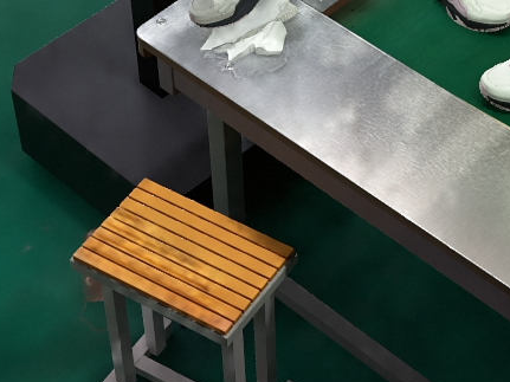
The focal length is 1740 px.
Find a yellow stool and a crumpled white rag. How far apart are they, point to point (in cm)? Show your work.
Yellow stool: at (160, 225), depth: about 348.4 cm
Crumpled white rag: at (268, 37), depth: about 341.2 cm
Offset in the image plane: about 42.9 cm
Depth offset = 348.4 - 341.2 = 7.2 cm
Straight-line distance = sqrt(offset in the image plane^2 + depth offset^2) = sqrt(42.9^2 + 7.2^2) = 43.5 cm
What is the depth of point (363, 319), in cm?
397.2
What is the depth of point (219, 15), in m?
3.342
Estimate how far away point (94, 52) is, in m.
4.201
